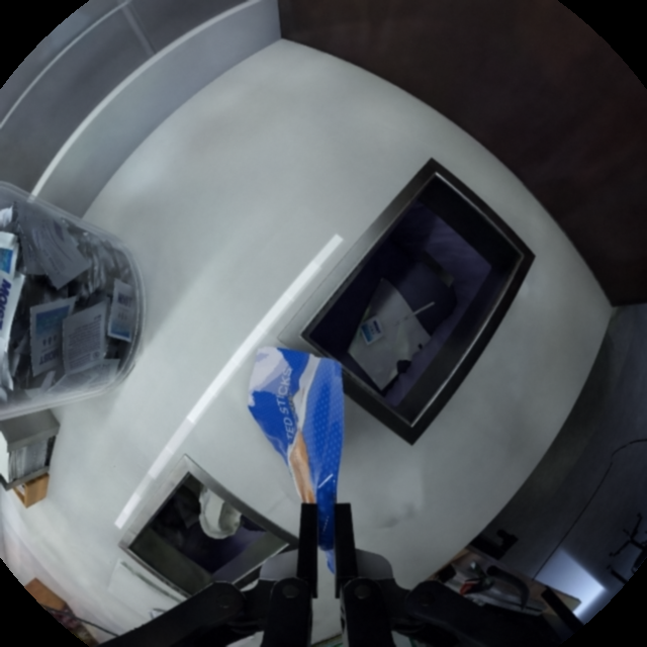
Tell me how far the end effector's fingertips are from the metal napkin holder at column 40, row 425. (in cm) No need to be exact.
45 centimetres
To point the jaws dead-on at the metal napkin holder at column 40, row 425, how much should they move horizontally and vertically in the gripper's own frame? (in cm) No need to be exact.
left 42 centimetres; down 9 centimetres
